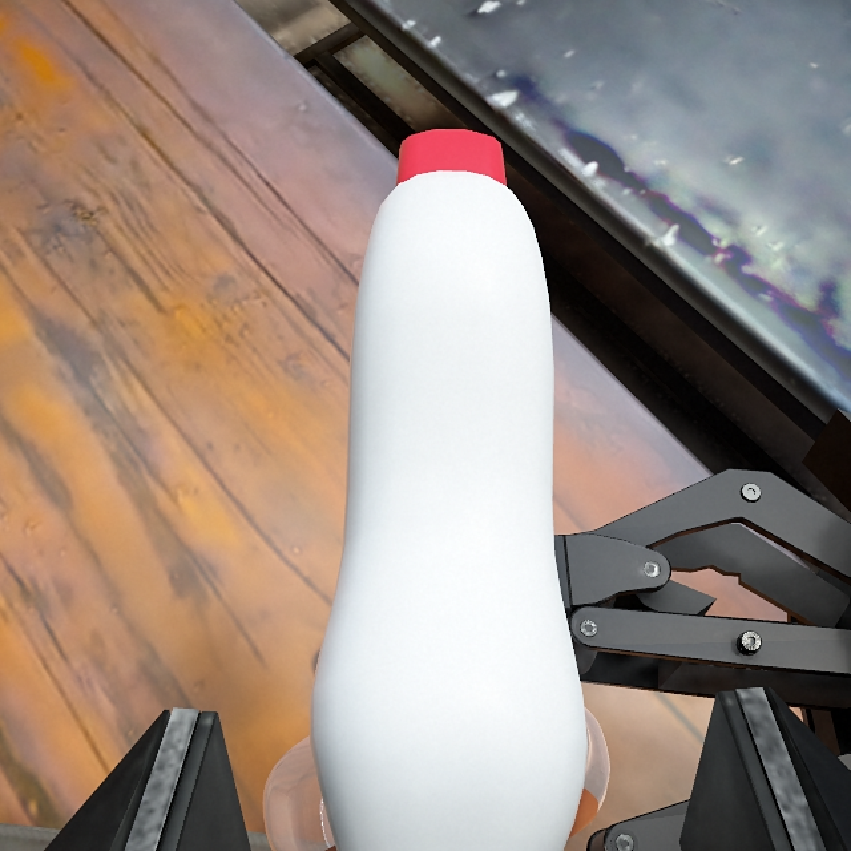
In the left-right direction, the point at 436,255 is displaced from the claw by 4 mm left.
The side offset from the fingertips to the point at 799,644 works out to 58 mm right.
Measured left/right from the fingertips, the point at 81,313 sits 159 mm left.
For the fingertips to be even with the point at 81,313, the arm must advance 300 mm.
The remaining forward travel before the fingers are even with the point at 799,644 is 42 mm.
From the viewpoint of this photo, the point at 436,255 is 104 mm away.
